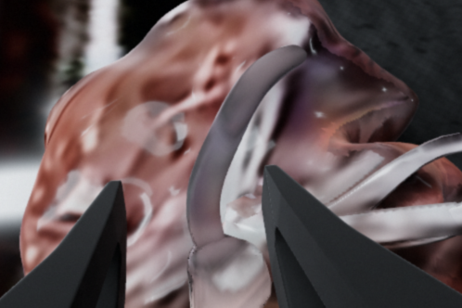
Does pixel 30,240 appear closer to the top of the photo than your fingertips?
No.
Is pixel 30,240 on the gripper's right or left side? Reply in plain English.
Pretty sure it's left.
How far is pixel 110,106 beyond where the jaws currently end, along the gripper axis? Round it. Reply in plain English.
Something like 5 centimetres.
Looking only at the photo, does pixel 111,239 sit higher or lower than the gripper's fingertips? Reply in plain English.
In the photo, pixel 111,239 appears lower than the gripper's fingertips.
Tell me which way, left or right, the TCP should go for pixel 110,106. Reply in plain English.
Pixel 110,106? left.
